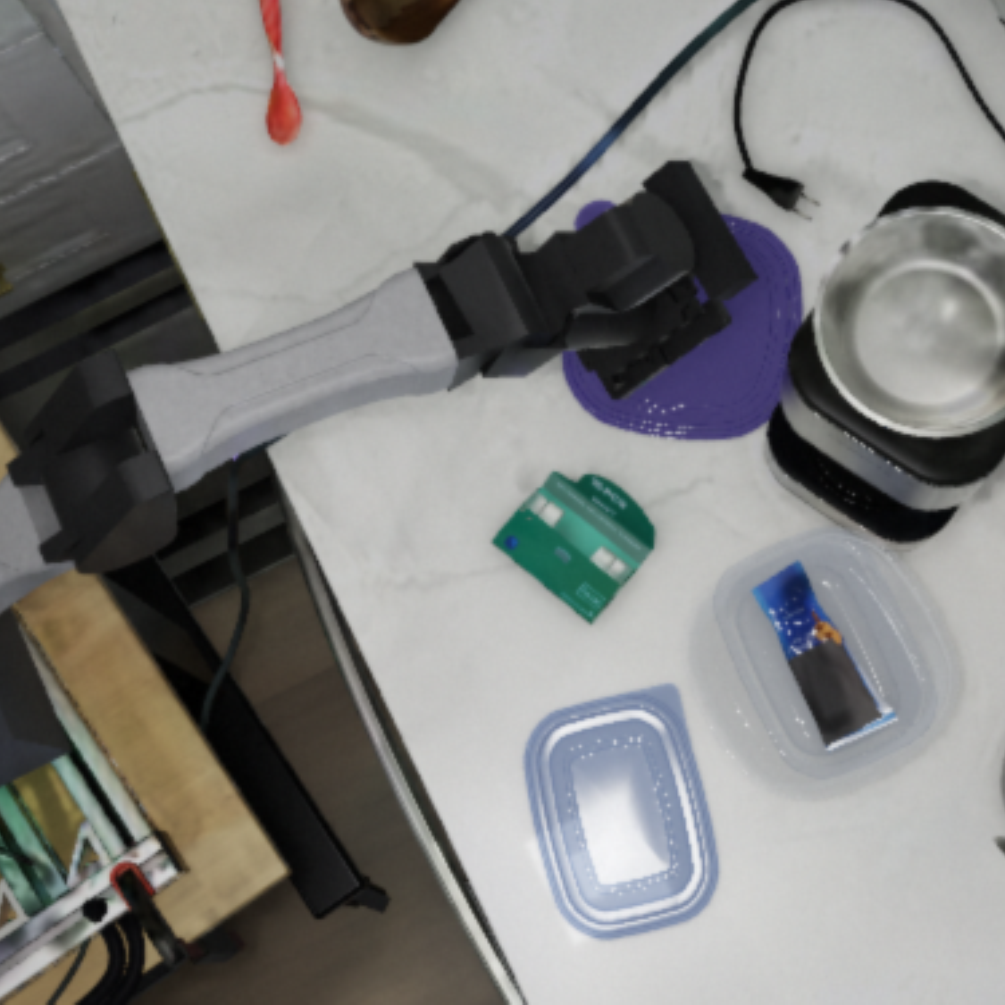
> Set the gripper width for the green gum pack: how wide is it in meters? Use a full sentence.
The width across the green gum pack works out to 0.09 meters.
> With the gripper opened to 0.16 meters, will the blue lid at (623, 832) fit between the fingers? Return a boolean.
True
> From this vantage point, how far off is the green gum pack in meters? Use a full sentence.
The camera depth at the green gum pack is 1.38 meters.
